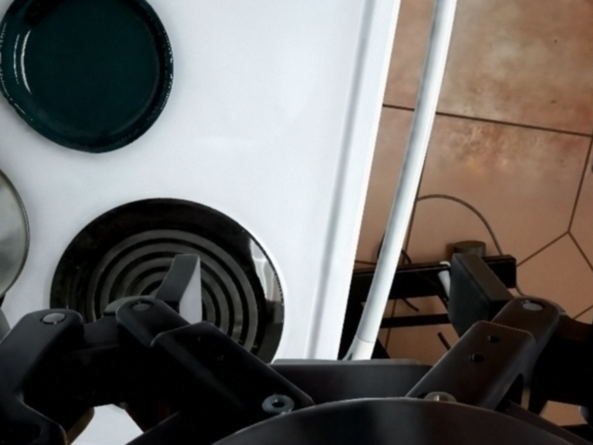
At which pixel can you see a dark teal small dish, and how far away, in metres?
(86, 37), 0.475 metres

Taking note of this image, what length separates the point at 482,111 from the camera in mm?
1392

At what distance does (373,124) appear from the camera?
0.495 metres

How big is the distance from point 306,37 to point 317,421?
449mm

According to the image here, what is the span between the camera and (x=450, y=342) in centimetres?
151.2

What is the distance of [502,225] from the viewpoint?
1.450 meters

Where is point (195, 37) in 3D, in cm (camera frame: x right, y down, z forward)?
(-7.6, -13.9, 48.4)

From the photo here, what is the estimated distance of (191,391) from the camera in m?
0.130

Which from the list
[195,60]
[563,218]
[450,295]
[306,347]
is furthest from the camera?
[563,218]

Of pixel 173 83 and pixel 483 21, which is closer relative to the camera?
pixel 173 83

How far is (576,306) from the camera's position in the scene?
4.917ft

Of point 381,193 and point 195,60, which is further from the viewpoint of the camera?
point 381,193

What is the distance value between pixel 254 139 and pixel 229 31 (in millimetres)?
82

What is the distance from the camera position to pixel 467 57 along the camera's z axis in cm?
136.6

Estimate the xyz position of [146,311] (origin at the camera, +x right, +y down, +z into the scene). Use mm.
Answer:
(-34, 20, 145)

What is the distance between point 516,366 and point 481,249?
131.4cm

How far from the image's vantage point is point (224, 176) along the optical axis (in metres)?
0.508

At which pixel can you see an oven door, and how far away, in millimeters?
(437, 61), 553 millimeters

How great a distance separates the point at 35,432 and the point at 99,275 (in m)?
0.427
